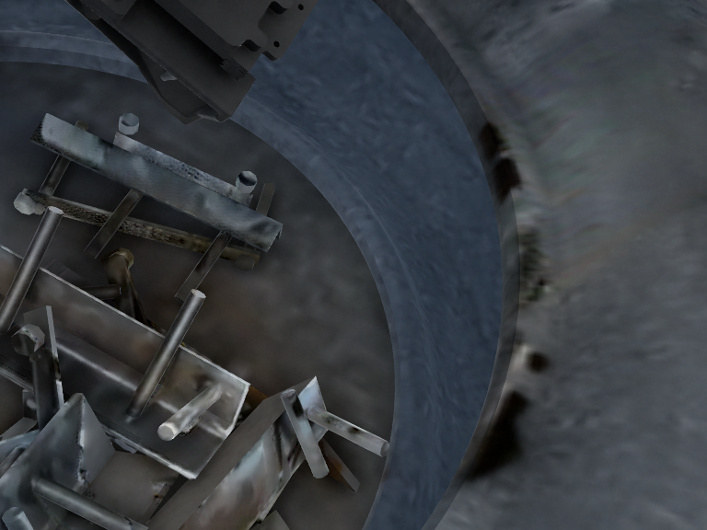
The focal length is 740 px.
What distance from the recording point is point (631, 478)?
0.202 meters

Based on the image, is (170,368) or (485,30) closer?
(485,30)

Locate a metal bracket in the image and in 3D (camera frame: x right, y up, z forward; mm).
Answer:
[205, 196], at (-87, 40, 439)

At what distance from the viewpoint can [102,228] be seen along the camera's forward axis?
0.427 metres

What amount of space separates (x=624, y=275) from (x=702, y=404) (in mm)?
53

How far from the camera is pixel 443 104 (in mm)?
536

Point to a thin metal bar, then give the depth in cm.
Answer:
[46,199], 43.4 cm

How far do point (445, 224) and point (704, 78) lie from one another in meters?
0.243

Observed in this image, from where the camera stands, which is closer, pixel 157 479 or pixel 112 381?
pixel 157 479

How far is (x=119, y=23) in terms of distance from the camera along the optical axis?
26.3cm

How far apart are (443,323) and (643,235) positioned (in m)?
0.208

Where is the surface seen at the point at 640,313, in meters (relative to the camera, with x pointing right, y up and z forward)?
(0.092, -0.015, 0.238)

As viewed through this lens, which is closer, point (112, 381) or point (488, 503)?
point (488, 503)

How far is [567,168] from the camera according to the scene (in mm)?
285

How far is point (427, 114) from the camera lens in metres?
0.542

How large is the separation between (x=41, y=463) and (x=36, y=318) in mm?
62

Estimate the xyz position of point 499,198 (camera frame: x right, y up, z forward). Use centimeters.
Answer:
(5.7, 2.6, 29.1)

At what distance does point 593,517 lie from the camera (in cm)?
19.7

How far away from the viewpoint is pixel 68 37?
1.480 ft
